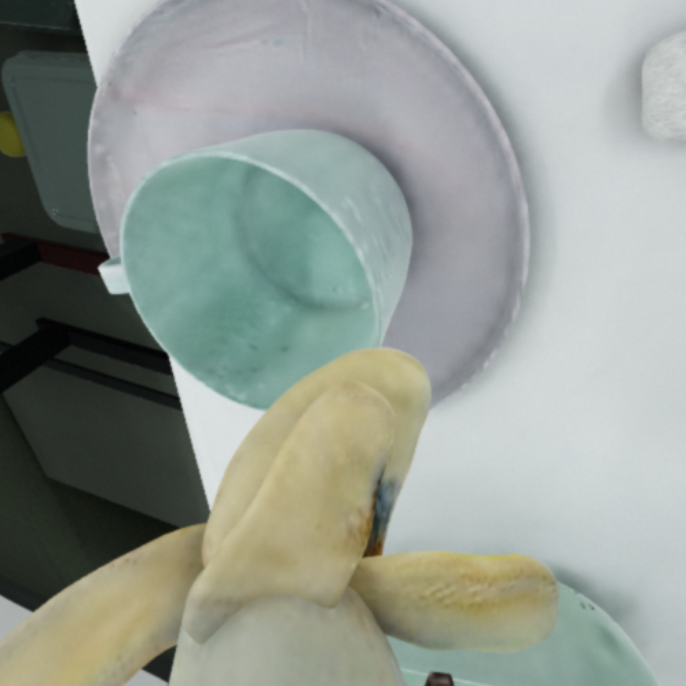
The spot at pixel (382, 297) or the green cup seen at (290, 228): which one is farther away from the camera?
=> the green cup seen at (290, 228)
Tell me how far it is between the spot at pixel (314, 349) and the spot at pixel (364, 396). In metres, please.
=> 0.158 m
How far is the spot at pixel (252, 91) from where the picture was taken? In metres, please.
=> 0.230 m
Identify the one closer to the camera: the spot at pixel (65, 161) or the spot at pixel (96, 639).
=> the spot at pixel (96, 639)
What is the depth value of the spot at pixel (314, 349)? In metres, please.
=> 0.264 m
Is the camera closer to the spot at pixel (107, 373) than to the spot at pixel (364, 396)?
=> no
